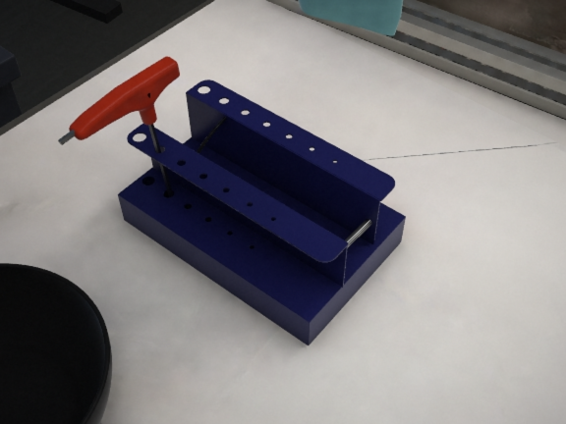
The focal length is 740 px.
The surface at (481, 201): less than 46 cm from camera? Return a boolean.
false

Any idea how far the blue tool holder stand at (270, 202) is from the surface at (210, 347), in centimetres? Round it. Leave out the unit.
11

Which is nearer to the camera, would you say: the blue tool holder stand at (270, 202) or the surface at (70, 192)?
blue tool holder stand at (270, 202)

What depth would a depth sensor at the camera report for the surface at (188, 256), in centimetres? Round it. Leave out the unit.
57

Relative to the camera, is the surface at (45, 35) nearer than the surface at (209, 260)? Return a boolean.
false

